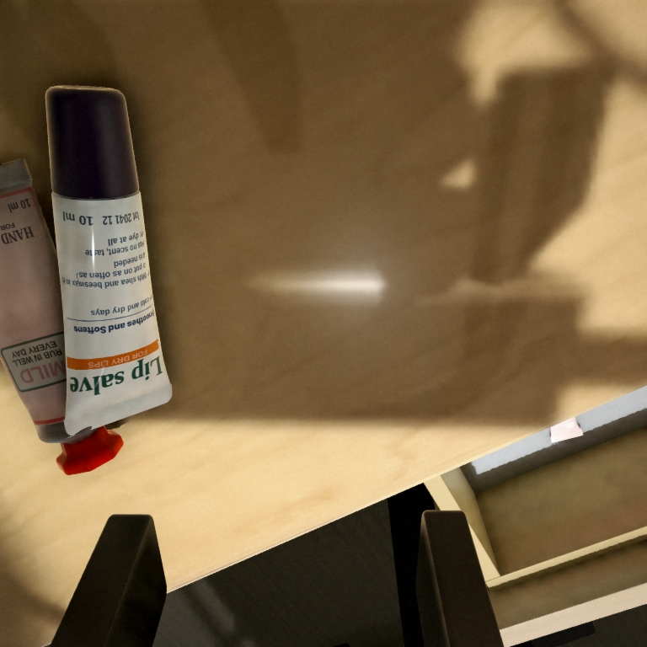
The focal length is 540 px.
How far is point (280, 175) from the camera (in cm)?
13.0
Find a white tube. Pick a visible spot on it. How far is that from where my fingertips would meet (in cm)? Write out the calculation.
Where the fingertips would meet: pixel (289, 541), depth ≈ 10.1 cm
White tube: pixel (102, 334), depth ≈ 13.0 cm
Forward = object depth - fingertip depth = 13.0 - 10.1 = 2.9 cm
Right of the fingertips ≈ -4.7 cm
Down from the fingertips ≈ -3.8 cm
Straight-line distance = √(forward² + right² + down²) = √(2.9² + (-4.7)² + (-3.8)²) = 6.7 cm
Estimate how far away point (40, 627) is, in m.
0.206
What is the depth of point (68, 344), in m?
0.131
